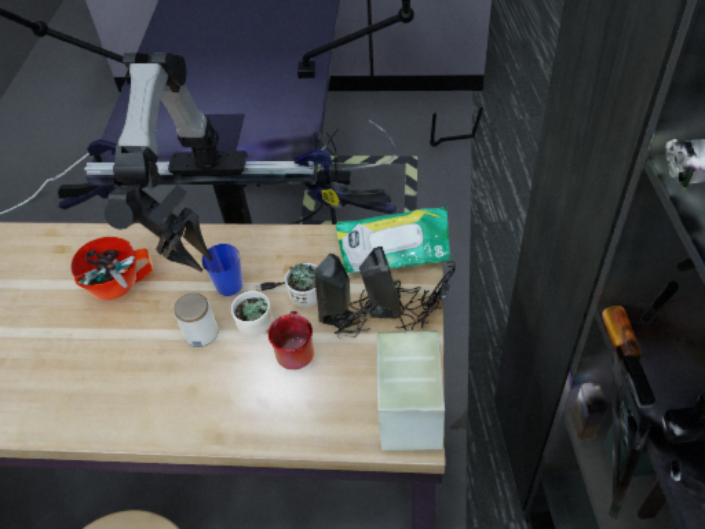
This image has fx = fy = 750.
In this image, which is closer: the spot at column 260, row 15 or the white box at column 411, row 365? white box at column 411, row 365
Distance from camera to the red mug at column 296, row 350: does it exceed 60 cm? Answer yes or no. Yes.
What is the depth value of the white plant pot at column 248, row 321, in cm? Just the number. 152
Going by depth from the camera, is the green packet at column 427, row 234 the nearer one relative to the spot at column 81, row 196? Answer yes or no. Yes.
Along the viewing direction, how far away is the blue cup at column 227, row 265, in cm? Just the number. 165
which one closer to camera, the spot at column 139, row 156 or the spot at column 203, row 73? spot at column 139, row 156
